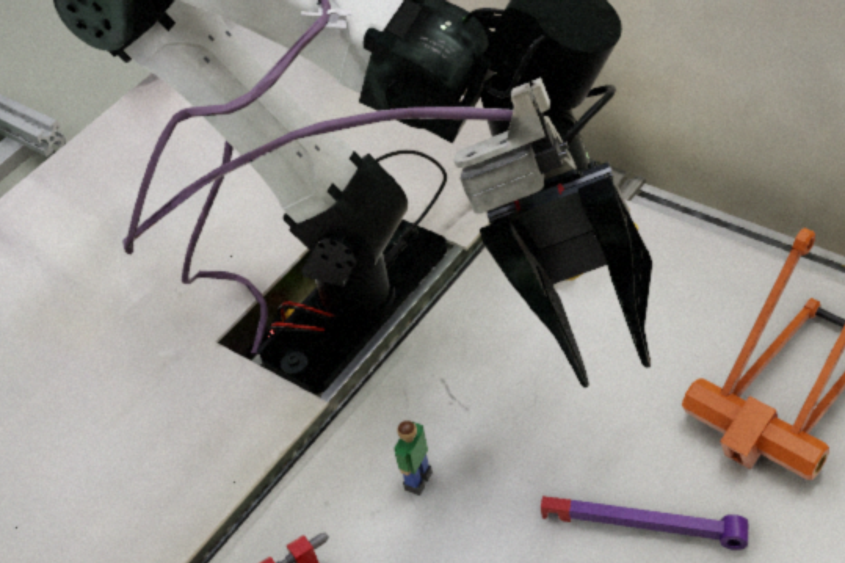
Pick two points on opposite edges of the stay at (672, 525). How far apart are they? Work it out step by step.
True span ≈ 14.9 cm
Opposite edges: (541, 513), (749, 533)
Apparent span = √((749 - 541)² + (533 - 513)²) = 209 px
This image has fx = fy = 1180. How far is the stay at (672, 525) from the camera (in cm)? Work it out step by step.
Depth = focal length × true span / apparent span = 1180 × 14.9 / 209 = 84.1 cm
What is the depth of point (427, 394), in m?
0.988
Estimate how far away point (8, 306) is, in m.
1.123
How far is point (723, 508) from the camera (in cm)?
87.4
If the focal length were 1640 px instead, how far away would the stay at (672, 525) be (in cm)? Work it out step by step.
Depth = focal length × true span / apparent span = 1640 × 14.9 / 209 = 116.9 cm
